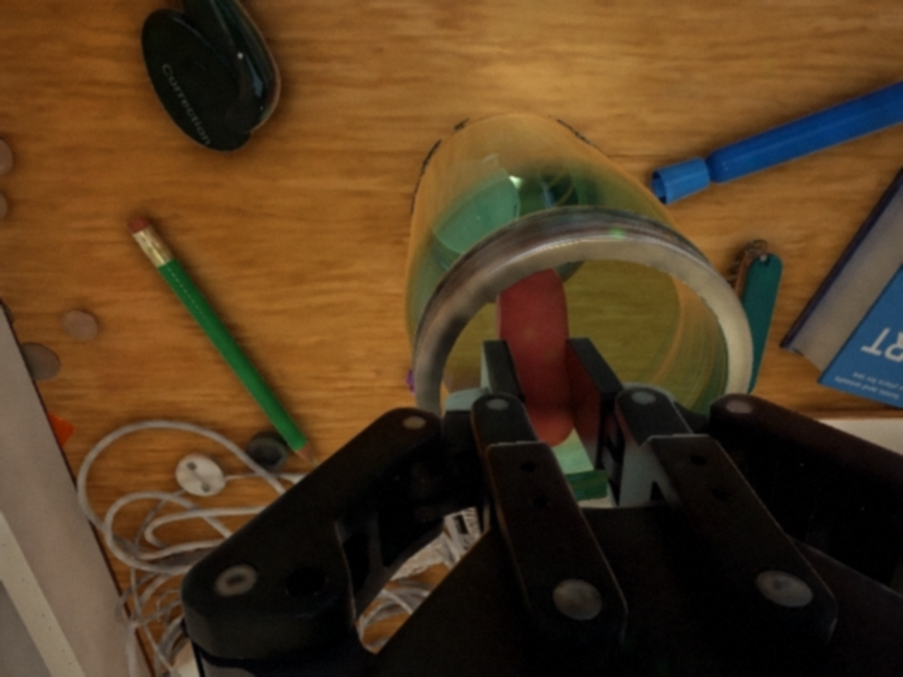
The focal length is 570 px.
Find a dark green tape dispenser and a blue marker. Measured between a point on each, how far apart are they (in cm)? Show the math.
Dark green tape dispenser: at (226, 64), depth ≈ 24.1 cm
Blue marker: at (800, 130), depth ≈ 26.4 cm
Gap across the image ≈ 25.7 cm
Depth gap = 26.4 - 24.1 = 2.3 cm
Distance = √(gap across the image² + depth gap²) = √(25.7² + 2.3²) = 25.8 cm
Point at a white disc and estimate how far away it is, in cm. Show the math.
Location: (208, 478)
Edge pixels: (179, 463), (224, 485)
Size in the image = √((224 - 179)² + (485 - 463)²) = 50 px
Actual size ≈ 3.1 cm
Distance from the camera = focal length × actual size / size in the image = 570 × 3.1 / 50 = 35.3 cm
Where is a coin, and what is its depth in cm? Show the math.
Location: (74, 327)
Edge pixels: (61, 324), (98, 324)
Size in the image = 98 - 61 = 37 px
Actual size ≈ 2.0 cm
Distance from the camera = focal length × actual size / size in the image = 570 × 2.0 / 37 = 30.8 cm
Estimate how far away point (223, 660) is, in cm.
7.8
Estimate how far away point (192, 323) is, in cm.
31.9
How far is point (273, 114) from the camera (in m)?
0.269
